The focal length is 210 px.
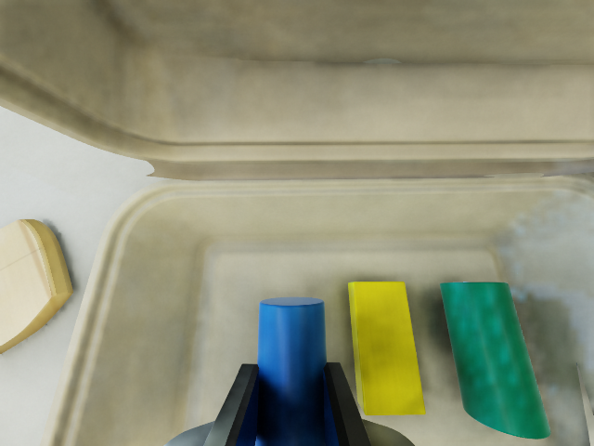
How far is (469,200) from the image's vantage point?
10.6 centimetres

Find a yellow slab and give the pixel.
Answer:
(388, 359)

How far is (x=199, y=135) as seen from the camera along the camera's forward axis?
0.082 metres

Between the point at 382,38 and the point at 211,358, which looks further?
the point at 211,358

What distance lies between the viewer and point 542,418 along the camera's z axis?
0.080 meters

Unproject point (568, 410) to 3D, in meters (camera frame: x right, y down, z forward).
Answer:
(0.131, 0.090, 0.100)

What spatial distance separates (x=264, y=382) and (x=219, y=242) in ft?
0.269

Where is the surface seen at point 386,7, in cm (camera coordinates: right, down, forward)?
(2.5, -6.0, 5.8)

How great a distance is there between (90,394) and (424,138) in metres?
0.163

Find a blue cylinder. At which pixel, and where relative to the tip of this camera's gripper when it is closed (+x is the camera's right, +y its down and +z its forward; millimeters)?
(301, 326), offset (3, -28, -7)

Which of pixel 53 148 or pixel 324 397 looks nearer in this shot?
pixel 324 397

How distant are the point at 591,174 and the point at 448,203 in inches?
4.43

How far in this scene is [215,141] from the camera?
84 millimetres

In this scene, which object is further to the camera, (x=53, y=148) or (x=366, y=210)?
(x=53, y=148)

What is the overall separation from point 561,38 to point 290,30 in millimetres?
86

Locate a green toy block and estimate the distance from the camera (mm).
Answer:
[486, 334], 90 mm

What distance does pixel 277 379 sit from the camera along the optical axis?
0.070 m

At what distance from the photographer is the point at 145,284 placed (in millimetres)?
100

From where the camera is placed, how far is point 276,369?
7.1cm

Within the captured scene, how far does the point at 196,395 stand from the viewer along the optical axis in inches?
4.19
